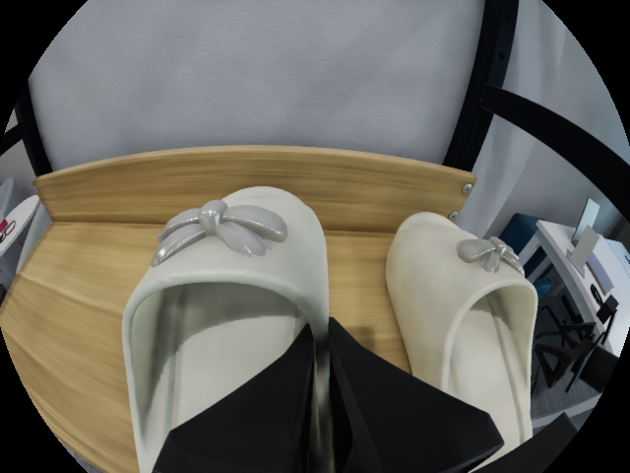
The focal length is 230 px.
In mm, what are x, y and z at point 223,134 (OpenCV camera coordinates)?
(-86, -96, 187)

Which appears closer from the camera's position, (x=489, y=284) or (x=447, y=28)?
(x=489, y=284)

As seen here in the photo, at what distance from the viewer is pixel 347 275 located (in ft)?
0.606

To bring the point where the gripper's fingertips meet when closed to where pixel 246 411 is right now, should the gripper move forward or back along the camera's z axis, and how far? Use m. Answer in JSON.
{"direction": "back", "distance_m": 0.063}

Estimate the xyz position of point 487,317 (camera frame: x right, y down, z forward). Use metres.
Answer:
(0.133, 0.063, 0.131)

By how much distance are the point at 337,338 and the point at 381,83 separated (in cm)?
19.6

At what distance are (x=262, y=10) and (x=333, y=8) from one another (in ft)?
0.182

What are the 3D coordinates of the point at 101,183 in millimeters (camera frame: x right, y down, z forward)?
(-230, -57, 162)

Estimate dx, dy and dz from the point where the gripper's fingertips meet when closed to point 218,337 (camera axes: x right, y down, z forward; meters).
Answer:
(-0.050, 0.009, 0.004)

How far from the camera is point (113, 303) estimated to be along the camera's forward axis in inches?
5.25

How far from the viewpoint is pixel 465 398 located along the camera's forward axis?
8.9 cm

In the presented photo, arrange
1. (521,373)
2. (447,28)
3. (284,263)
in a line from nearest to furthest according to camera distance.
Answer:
(284,263) < (521,373) < (447,28)

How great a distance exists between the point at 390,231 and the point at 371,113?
119 mm

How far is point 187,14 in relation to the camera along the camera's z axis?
0.326ft

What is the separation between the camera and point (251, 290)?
11.9cm

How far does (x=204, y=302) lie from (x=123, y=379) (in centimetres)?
9.9

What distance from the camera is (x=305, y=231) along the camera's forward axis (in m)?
0.103

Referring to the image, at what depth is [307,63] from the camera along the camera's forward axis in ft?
0.482

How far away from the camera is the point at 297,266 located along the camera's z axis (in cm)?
7.4

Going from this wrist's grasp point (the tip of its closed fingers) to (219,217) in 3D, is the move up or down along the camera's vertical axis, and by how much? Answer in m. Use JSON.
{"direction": "up", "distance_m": 0.048}

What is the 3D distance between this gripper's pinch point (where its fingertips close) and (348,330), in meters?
0.065

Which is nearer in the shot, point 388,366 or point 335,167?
point 388,366

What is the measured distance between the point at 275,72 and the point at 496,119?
0.235 metres

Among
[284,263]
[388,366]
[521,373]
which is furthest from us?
[521,373]

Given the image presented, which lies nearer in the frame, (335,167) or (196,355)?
(196,355)

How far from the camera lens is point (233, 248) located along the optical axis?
0.067 meters

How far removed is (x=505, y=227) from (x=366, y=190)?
1664 mm
